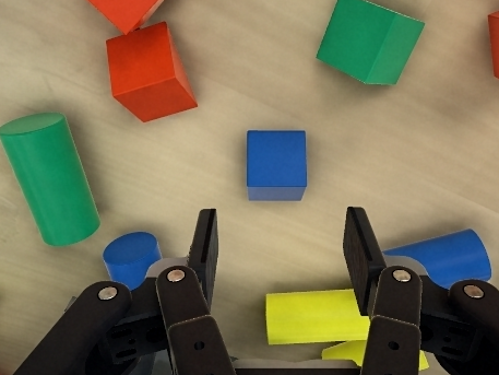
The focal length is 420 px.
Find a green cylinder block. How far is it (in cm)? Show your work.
Pixel: (56, 214)
Opposite edges: (28, 115), (72, 243)
Size in the image = √((72 − 28)² + (243 − 115)²) = 135 px
Real size ≈ 6.5 cm
Depth = focal length × real size / size in the image = 420 × 6.5 / 135 = 20.2 cm
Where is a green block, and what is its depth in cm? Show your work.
Pixel: (346, 40)
Opposite edges: (327, 27), (408, 57)
Size in the image = √((408 − 327)² + (57 − 27)²) = 86 px
Real size ≈ 4.0 cm
Depth = focal length × real size / size in the image = 420 × 4.0 / 86 = 19.5 cm
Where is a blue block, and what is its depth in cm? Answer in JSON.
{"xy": [287, 163], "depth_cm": 20.6}
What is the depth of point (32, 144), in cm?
18.4
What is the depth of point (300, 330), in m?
0.240
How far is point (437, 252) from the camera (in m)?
0.224
